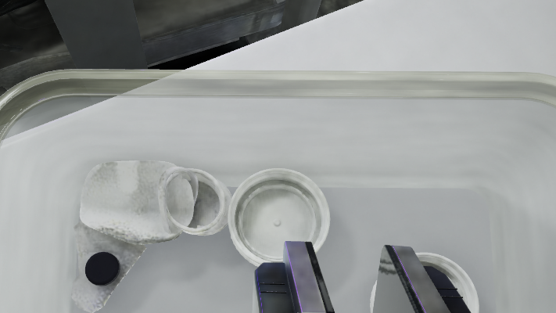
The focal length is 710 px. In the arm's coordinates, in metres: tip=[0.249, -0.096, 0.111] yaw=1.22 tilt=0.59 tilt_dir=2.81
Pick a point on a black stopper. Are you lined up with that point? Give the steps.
Black stopper: at (95, 271)
Going straight down, the gripper lands at: (312, 304)
Offset right in the picture ≈ -0.069 m
Offset up in the picture ≈ 0.007 m
Picture right, in the arm's axes = (cos(yaw), sin(yaw)) = (cos(1.22), sin(1.22)) = (0.344, 0.939)
Picture up, in the arm's axes = (-sin(yaw), cos(yaw)) = (-0.939, 0.344)
Move = offset right · picture right + offset up · picture up = -0.069 · (0.344, 0.939) + 0.007 · (-0.939, 0.344) = (-0.030, -0.062) m
Target = tip + move = (0.249, -0.096) + (-0.030, -0.062) = (0.219, -0.158) m
Length of the move = √((-0.030)² + (-0.062)²) = 0.069 m
Lined up (within 0.02 m)? 0.069 ≥ 0.02, so no
